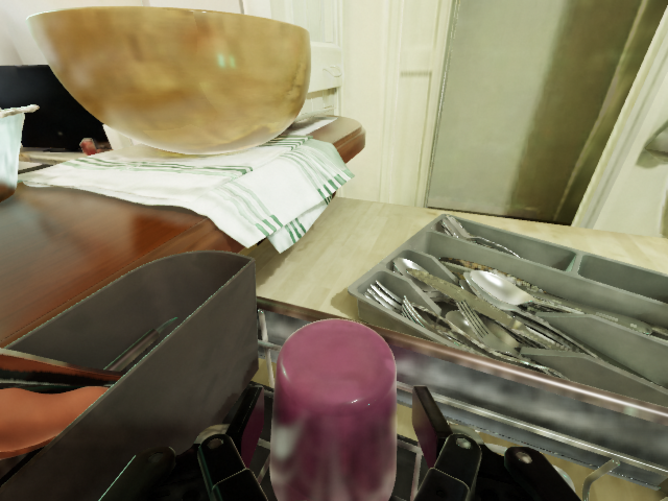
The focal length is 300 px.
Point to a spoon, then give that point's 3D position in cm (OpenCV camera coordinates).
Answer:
(500, 287), at (20.0, 4.5, 36.2)

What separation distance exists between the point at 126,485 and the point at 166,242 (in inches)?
5.70

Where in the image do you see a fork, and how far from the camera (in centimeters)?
(490, 342), 30.0 centimeters

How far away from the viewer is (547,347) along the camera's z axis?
290mm

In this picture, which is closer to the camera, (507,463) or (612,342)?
(507,463)

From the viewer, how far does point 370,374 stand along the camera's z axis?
0.134 m

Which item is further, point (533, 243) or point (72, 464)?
point (533, 243)

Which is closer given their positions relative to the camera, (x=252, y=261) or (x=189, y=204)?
(x=252, y=261)

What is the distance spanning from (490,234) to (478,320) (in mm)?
185

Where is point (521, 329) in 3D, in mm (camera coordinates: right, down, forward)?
(189, 80, 304)

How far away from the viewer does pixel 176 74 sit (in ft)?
0.844

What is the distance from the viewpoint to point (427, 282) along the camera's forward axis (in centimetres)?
36.1

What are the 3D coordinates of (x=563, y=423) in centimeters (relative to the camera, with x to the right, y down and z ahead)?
(12.7, 9.5, 16.6)

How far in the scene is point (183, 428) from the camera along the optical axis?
0.510ft

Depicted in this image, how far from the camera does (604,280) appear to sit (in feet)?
1.246

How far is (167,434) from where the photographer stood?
144mm

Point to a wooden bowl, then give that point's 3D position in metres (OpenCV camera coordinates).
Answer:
[262,88], at (-0.071, -0.160, 0.297)

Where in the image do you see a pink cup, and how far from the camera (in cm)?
(328,386), 12.7 cm

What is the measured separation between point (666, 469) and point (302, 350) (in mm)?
189

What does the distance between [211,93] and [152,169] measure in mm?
99

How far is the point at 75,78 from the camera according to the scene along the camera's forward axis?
268 millimetres

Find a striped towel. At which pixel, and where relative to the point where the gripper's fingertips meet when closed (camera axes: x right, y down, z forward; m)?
(259, 209), offset (-0.069, -0.114, 0.104)
